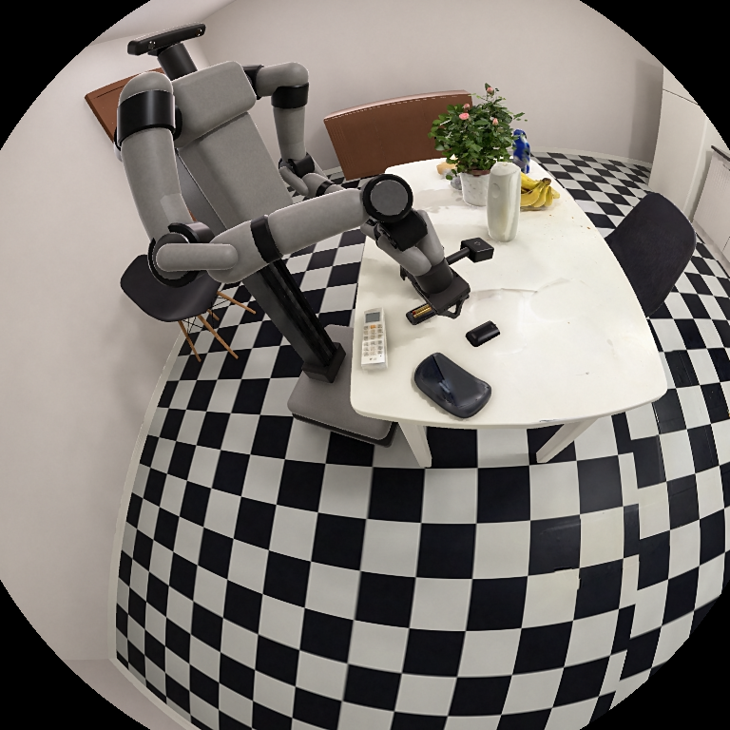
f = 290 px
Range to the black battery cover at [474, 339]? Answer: roughly 0.509 m
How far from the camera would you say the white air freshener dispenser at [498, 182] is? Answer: roughly 0.510 m
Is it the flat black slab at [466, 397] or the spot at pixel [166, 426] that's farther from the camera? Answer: the spot at pixel [166, 426]
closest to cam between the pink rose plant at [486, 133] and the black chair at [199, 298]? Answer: the pink rose plant
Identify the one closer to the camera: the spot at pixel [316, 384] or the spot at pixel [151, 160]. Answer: the spot at pixel [151, 160]
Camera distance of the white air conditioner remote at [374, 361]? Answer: roughly 0.532 m
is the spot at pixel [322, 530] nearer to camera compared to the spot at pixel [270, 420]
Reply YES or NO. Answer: YES
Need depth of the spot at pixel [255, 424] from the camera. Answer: roughly 1.463 m
